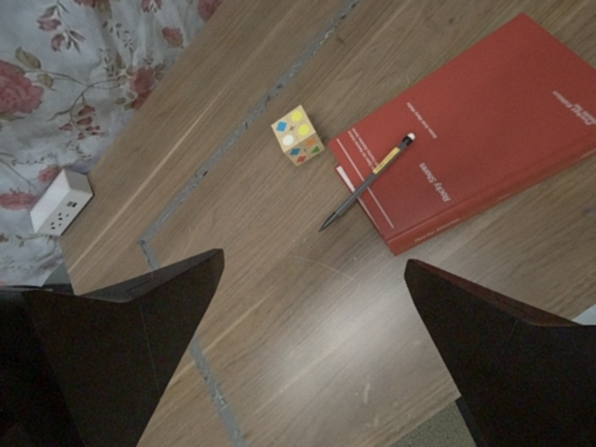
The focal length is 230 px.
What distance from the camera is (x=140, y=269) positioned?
44.0 cm

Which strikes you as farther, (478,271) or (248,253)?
(248,253)

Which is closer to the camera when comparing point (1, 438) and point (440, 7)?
point (1, 438)

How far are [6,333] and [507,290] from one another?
1.105 ft

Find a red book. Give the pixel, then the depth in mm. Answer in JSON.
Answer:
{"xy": [526, 137], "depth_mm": 224}

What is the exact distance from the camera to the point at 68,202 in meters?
0.506

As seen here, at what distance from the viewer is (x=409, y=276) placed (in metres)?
0.106

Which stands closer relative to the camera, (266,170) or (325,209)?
(325,209)

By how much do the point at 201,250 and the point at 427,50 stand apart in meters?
0.444

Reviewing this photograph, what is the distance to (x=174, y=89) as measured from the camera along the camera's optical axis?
1.608ft

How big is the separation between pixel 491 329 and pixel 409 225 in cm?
19.7

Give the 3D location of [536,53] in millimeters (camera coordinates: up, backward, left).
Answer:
(170, -232, -239)

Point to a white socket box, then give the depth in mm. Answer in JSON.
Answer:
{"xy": [73, 197], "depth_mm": 505}

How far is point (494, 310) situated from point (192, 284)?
9.4cm

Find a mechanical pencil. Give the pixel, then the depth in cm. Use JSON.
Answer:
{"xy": [407, 140], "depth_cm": 25.4}

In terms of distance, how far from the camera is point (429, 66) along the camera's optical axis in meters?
0.306

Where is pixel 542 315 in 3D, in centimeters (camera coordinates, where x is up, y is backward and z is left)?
(-2.4, -6.1, -6.4)

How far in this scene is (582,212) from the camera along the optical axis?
0.751ft

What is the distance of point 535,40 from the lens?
235 mm

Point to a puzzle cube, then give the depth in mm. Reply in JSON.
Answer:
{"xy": [289, 127], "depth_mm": 311}

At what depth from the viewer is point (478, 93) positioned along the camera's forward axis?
0.806ft
